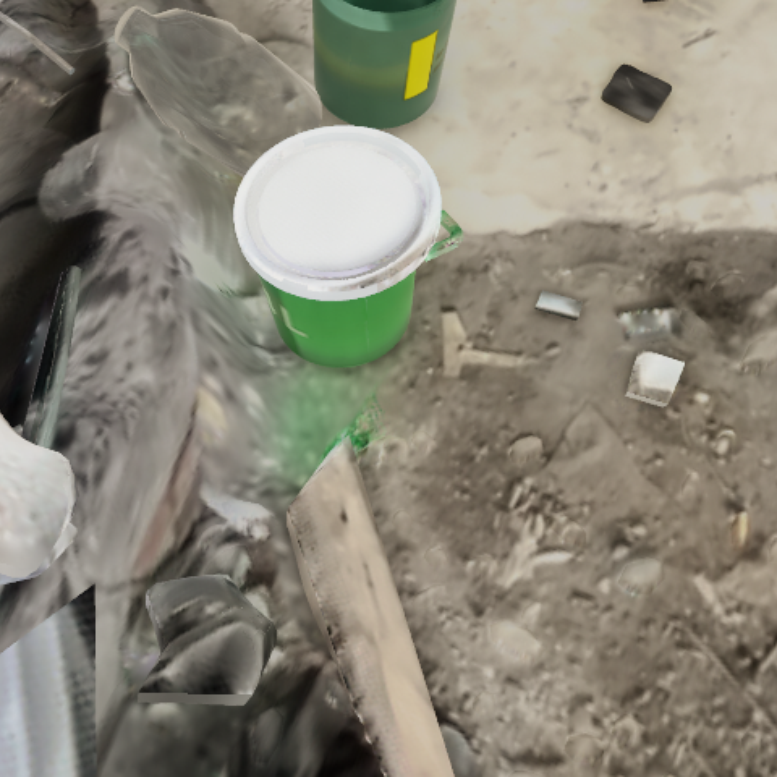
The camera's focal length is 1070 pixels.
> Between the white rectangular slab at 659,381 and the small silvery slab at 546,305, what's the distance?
0.5 feet
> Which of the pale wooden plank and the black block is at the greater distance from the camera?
the black block
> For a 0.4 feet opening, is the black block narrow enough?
yes
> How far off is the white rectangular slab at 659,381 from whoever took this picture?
3.9 feet
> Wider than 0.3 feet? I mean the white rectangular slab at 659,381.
no
